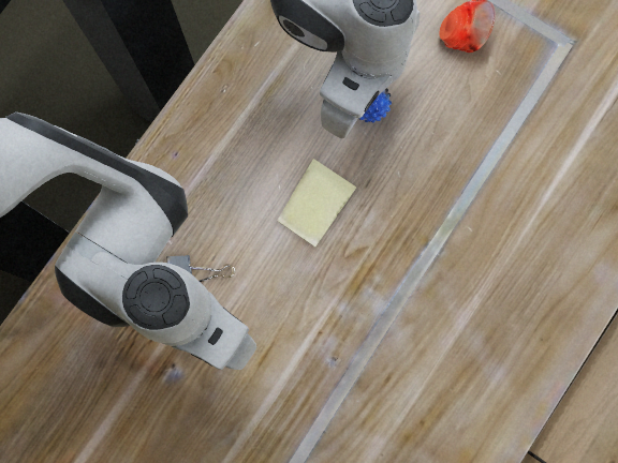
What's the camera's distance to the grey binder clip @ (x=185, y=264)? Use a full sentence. The distance between the camera and the grey binder clip @ (x=185, y=264) comes out to 1.26 m.
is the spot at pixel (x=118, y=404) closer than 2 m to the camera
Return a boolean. true
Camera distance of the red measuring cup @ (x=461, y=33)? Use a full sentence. The z-distance from the camera to the red measuring cup @ (x=461, y=33) is 1.27 m.
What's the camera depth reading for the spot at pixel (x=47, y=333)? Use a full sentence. The z-distance from the camera to the spot at pixel (x=47, y=333) is 1.25 m.
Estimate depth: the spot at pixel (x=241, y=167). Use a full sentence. The picture puts the spot at pixel (x=241, y=167) at a depth of 1.29 m.
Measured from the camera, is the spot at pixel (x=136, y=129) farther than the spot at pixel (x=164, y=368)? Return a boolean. true
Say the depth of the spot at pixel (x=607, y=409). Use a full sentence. In camera coordinates, the spot at pixel (x=607, y=409) has a depth of 1.26 m.
